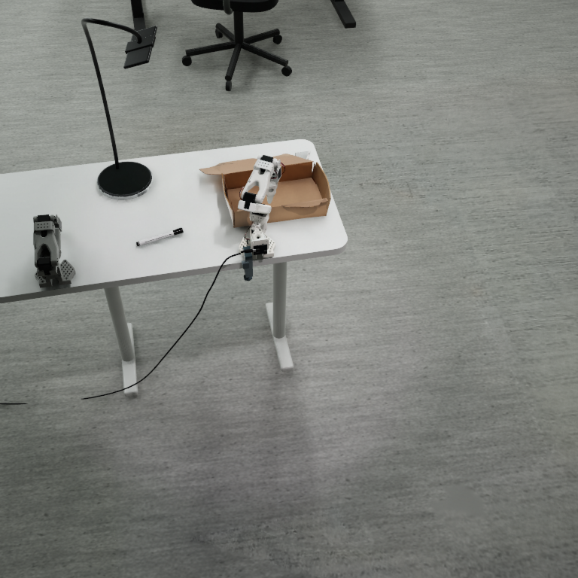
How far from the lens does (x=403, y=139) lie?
3776 mm

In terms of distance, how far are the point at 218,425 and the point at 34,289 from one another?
2.885 feet

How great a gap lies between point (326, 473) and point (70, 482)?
86.6cm

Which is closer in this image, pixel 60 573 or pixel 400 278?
pixel 60 573

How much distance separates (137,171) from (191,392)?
848 millimetres

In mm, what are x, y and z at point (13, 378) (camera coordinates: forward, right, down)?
(2715, -1037, 338)

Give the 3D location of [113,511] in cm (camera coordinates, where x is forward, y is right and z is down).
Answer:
(237.0, -57.7, 73.0)

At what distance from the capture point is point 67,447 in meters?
2.525

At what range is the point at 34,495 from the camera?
240.2 centimetres

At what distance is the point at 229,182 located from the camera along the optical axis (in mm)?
2313

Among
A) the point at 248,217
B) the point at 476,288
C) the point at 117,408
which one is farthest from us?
the point at 476,288

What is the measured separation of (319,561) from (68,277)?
1.166 meters

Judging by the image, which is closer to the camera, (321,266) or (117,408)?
(117,408)

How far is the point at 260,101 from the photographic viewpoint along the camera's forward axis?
398.6 cm

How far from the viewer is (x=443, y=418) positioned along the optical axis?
2.632 m

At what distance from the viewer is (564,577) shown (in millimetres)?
2251

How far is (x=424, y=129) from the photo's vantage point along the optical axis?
3843 millimetres

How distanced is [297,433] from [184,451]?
0.402 metres

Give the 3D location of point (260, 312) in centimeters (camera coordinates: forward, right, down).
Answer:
(295.8, -11.6, 9.7)

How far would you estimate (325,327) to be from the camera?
2.913 meters

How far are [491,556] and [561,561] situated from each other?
0.218 meters

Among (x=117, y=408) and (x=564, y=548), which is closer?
(x=564, y=548)

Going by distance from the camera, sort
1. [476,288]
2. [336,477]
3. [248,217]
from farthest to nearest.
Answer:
[476,288]
[336,477]
[248,217]
